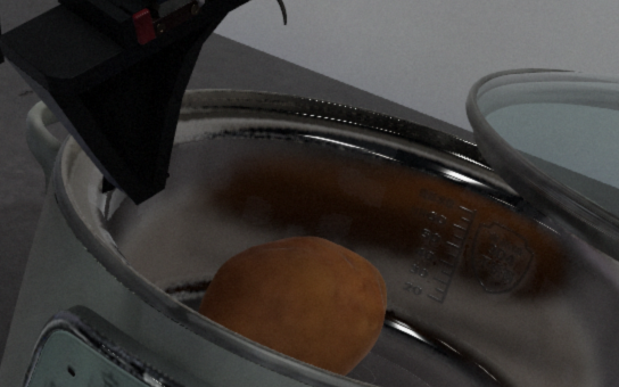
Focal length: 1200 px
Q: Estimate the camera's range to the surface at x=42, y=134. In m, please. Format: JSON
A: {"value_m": 0.459}
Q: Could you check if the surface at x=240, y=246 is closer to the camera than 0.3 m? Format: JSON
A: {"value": false}
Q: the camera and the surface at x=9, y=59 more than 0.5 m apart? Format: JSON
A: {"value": false}
